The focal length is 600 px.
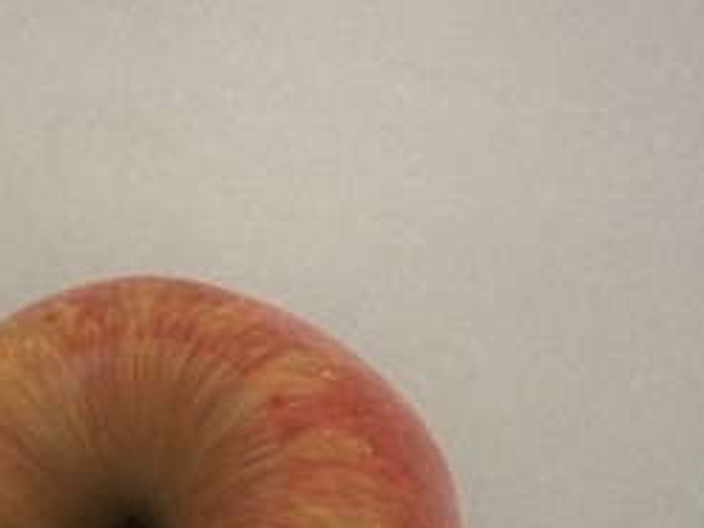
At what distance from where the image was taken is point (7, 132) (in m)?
0.155

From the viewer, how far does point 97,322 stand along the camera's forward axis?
0.060 m

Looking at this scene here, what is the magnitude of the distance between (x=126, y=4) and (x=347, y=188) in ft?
0.359

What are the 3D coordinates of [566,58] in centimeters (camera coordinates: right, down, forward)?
(7.9, -8.0, 25.4)

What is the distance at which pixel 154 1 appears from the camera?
0.210 meters

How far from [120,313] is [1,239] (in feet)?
0.318

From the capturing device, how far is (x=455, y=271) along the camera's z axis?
0.557 feet

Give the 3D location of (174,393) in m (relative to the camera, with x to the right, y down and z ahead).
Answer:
(-0.018, 0.013, 0.057)

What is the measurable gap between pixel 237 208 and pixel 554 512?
10.3cm

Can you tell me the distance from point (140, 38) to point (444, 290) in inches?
5.13

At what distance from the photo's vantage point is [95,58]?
0.183 metres

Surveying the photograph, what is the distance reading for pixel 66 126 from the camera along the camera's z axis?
0.532 ft

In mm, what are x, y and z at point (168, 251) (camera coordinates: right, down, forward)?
(-47, -3, 147)

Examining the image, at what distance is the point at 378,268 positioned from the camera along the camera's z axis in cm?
16.3

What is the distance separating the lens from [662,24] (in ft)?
0.958

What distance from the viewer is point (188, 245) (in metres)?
0.149
